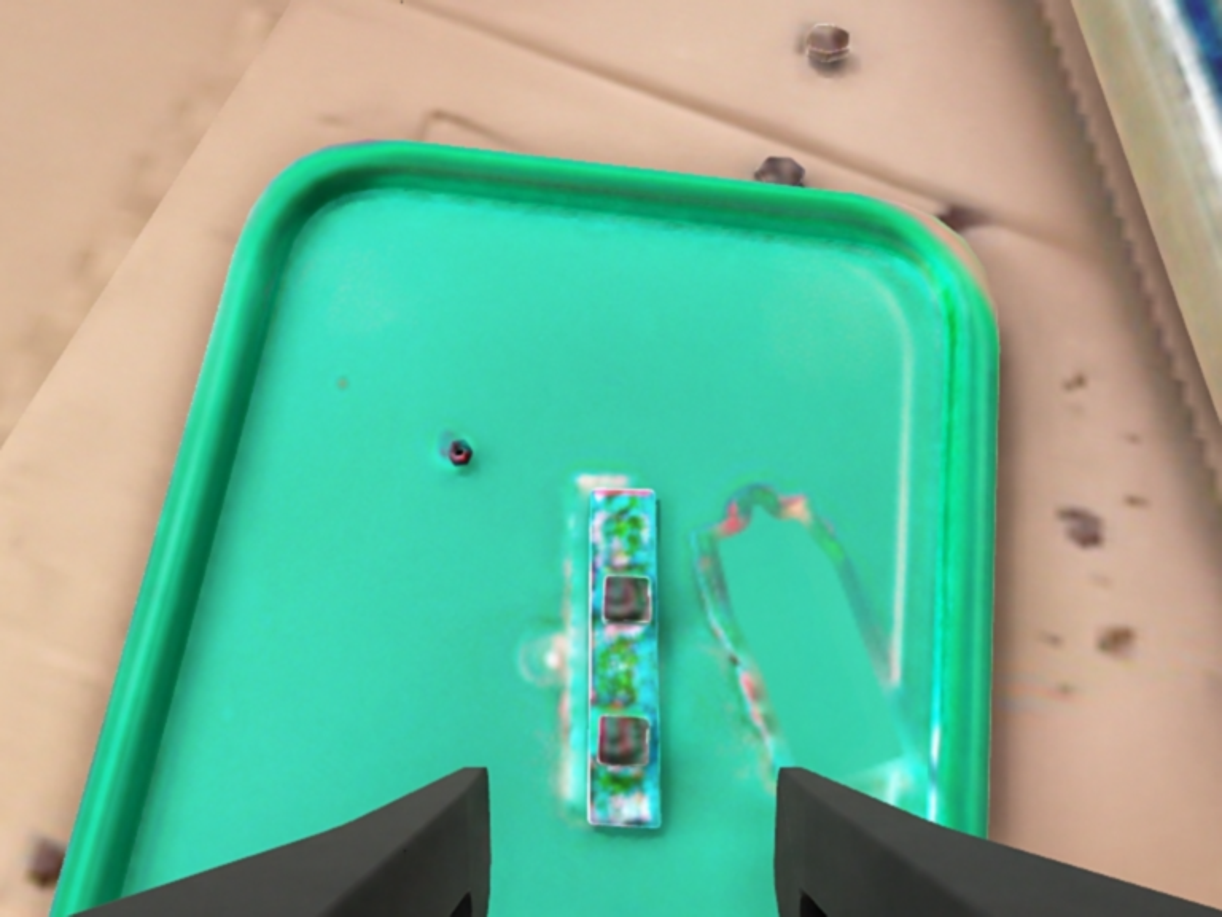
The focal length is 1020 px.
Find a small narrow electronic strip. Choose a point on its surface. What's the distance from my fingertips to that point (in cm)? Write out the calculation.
Where the fingertips would meet: pixel (632, 820), depth: about 11.4 cm
Small narrow electronic strip: pixel (624, 772), depth: about 16.7 cm
Forward = object depth - fingertip depth = 16.7 - 11.4 = 5.3 cm
Right of the fingertips: about 0.0 cm
Down from the fingertips: about 1.1 cm
Total distance = sqrt(forward^2 + right^2 + down^2) = sqrt(5.3^2 + 0.0^2 + 1.1^2) = 5.4 cm
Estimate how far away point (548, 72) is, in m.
0.220
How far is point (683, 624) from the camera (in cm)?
17.7
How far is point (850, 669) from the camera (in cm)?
17.5
